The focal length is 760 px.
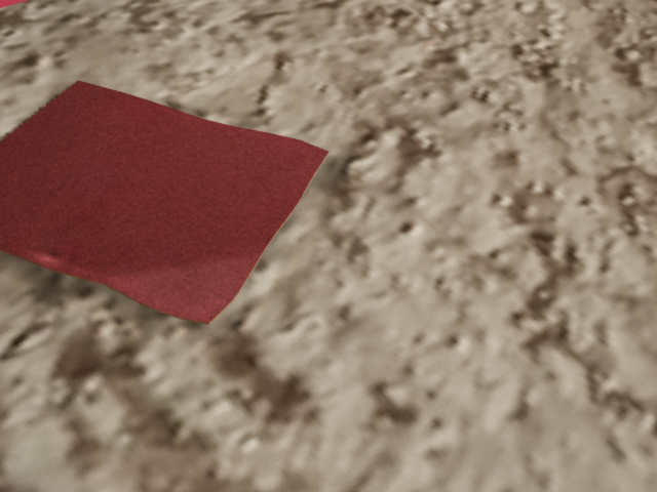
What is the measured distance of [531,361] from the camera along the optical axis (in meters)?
0.183

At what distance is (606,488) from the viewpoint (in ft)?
0.537

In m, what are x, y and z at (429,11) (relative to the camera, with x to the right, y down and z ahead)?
(0.036, -0.084, 0.273)

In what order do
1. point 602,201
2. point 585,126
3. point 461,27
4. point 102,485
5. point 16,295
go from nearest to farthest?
point 102,485
point 16,295
point 602,201
point 585,126
point 461,27

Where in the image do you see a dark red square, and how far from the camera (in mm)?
[168, 235], 194 mm

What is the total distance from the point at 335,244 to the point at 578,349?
6.6 cm

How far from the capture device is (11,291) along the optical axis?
0.183 m

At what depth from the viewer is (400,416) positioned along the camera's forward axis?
0.560 ft

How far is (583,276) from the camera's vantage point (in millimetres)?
201

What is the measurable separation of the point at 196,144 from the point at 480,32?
0.373 feet

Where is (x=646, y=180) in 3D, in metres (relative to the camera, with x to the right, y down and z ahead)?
(0.094, -0.019, 0.226)

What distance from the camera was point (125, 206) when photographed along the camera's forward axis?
200mm

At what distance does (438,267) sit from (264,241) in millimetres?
46

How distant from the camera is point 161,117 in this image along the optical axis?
0.224 meters

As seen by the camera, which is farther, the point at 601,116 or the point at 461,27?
the point at 461,27

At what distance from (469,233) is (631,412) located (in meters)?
0.061

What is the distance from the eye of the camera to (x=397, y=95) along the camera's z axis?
0.794ft

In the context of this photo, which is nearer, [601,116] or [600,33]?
[601,116]
